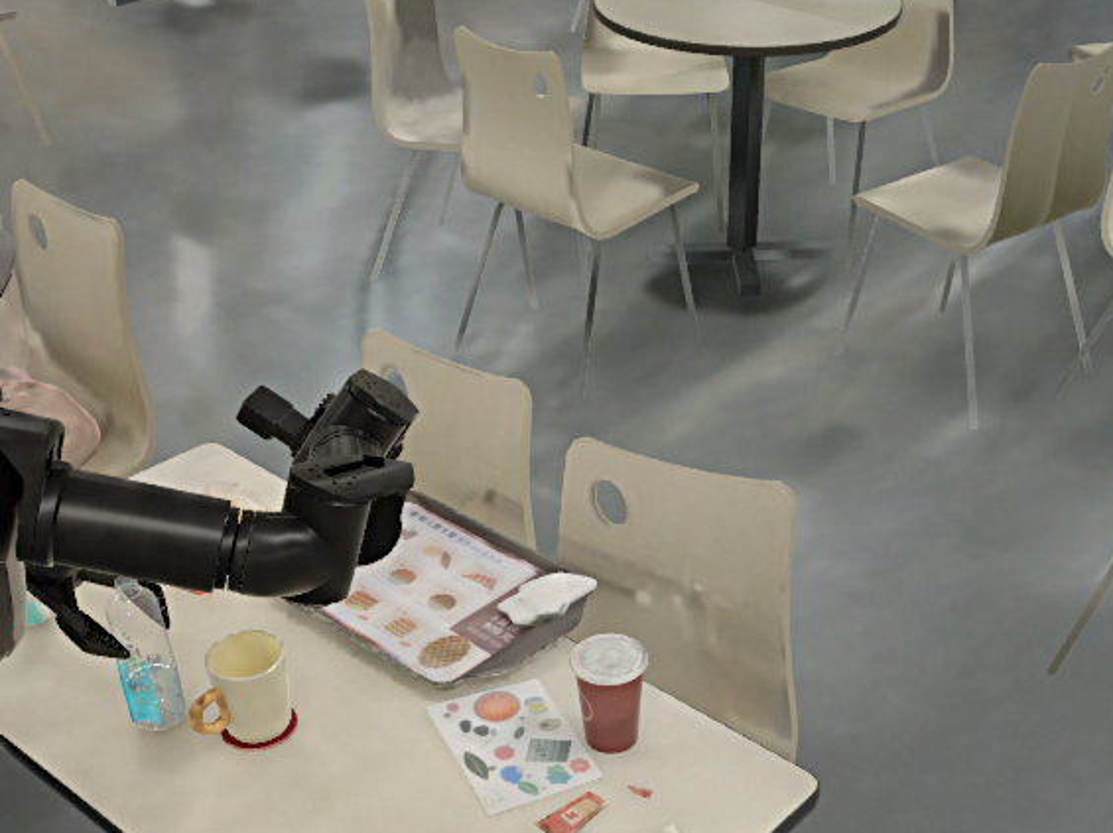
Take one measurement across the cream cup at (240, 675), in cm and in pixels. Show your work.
Actual size ≈ 13.1 cm
Opposite edges: (240, 630), (240, 740)
Apparent size = 740 - 630 = 110 px
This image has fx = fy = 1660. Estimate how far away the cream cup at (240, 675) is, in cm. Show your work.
Distance = focal length · actual size / apparent size = 1660 · 13.1 / 110 = 197.7 cm
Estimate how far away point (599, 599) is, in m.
2.431
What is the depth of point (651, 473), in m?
2.306
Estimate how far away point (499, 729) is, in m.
2.003
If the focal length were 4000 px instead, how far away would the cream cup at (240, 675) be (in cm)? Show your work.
Distance = focal length · actual size / apparent size = 4000 · 13.1 / 110 = 476.4 cm
